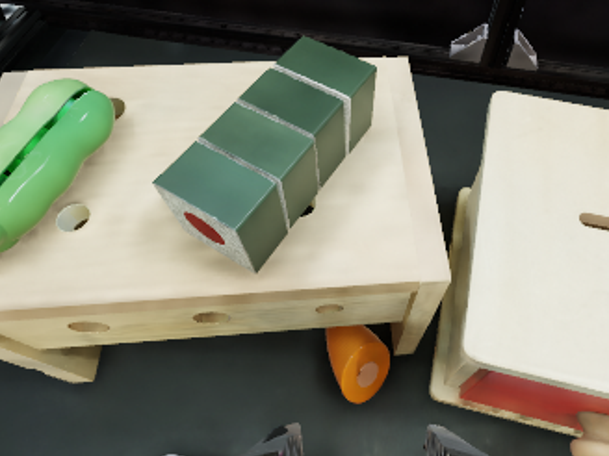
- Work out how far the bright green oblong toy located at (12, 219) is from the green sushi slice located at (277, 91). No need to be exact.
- about 11 cm
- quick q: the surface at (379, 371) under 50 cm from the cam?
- yep
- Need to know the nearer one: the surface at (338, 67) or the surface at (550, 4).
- the surface at (338, 67)
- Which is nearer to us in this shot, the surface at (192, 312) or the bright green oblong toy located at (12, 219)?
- the bright green oblong toy located at (12, 219)
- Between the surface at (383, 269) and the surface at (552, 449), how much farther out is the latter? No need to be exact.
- about 7 cm
